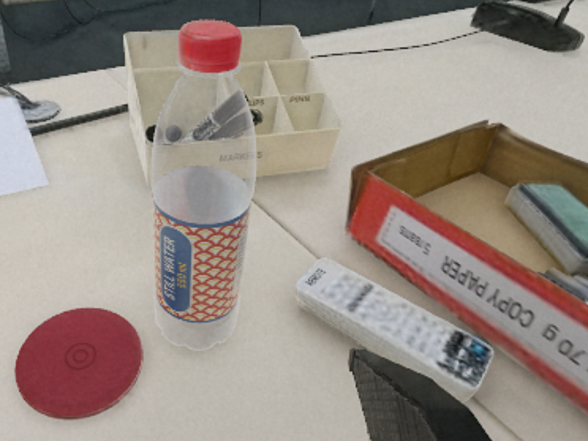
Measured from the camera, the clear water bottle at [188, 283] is 29.3 centimeters away.
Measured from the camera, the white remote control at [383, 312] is 37.6 centimeters away.
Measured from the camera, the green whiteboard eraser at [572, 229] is 48.1 centimeters away.
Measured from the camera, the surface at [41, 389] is 28.5 centimeters away.
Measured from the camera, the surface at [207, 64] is 22.0 centimeters away.
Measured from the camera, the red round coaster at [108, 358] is 31.4 centimeters away.
